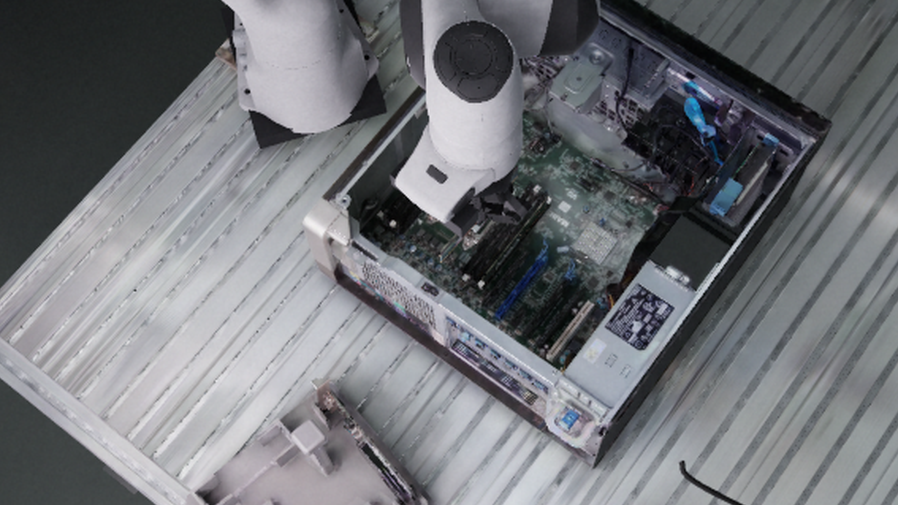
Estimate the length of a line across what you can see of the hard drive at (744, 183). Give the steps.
Actual size ~ 11.0 cm
Edge pixels: (723, 216), (776, 137)
Apparent size = sqrt((776 - 723)**2 + (216 - 137)**2) = 95 px
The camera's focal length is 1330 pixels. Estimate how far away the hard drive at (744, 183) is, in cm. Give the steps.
Depth = focal length * actual size / apparent size = 1330 * 11.0 / 95 = 154.0 cm
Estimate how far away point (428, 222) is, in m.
1.66
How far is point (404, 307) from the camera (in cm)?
157.9
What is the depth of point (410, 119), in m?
1.58
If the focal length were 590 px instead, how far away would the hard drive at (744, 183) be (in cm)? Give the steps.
Depth = focal length * actual size / apparent size = 590 * 11.0 / 95 = 68.3 cm
